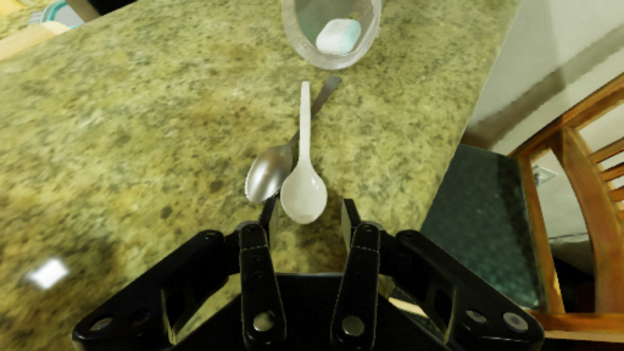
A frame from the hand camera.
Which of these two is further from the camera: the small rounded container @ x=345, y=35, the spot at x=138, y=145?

the small rounded container @ x=345, y=35

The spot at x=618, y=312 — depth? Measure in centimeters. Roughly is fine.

38 centimeters

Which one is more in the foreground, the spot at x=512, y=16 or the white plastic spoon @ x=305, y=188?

the white plastic spoon @ x=305, y=188

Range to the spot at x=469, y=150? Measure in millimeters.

651 millimeters

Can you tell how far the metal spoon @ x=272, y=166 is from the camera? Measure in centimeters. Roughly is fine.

19 centimeters

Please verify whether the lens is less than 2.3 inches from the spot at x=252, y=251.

no

